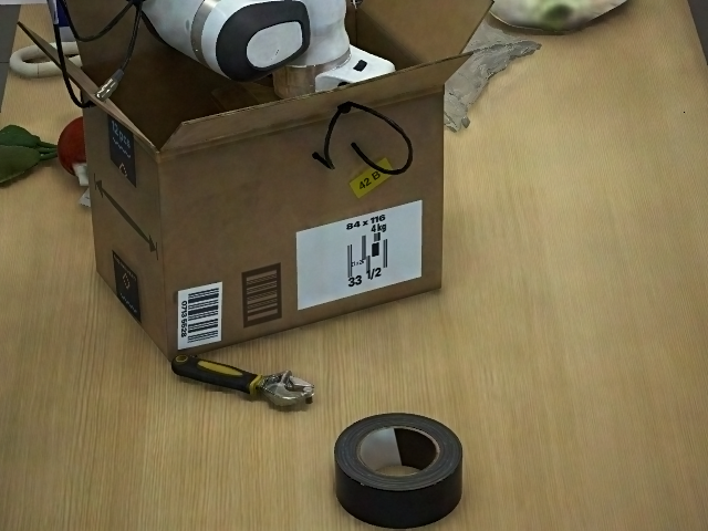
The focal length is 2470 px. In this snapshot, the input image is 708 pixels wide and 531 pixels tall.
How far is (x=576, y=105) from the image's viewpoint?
312.6cm

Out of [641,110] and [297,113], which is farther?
[641,110]

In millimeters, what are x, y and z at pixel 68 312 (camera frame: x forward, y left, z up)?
(2744, 318, -52)

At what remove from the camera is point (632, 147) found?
3.04 meters

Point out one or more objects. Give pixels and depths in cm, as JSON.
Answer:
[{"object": "dark tape roll", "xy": [423, 493], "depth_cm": 239.8}]

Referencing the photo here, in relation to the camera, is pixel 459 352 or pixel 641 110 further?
pixel 641 110

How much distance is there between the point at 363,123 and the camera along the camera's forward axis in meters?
2.61

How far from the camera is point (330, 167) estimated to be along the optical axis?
2.58 meters

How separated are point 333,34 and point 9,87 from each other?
0.70 m

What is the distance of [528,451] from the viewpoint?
2.52 m

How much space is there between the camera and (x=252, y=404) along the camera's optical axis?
2.59 metres

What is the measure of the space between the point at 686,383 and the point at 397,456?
1.111ft

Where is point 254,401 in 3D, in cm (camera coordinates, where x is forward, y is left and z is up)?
(259.9, 10.4, -14.3)

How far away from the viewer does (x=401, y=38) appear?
106.66 inches

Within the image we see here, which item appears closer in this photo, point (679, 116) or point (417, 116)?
point (417, 116)

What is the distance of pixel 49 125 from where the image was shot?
3.10 meters

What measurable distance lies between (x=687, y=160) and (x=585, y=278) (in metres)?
0.30

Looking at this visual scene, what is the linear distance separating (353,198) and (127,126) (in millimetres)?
288
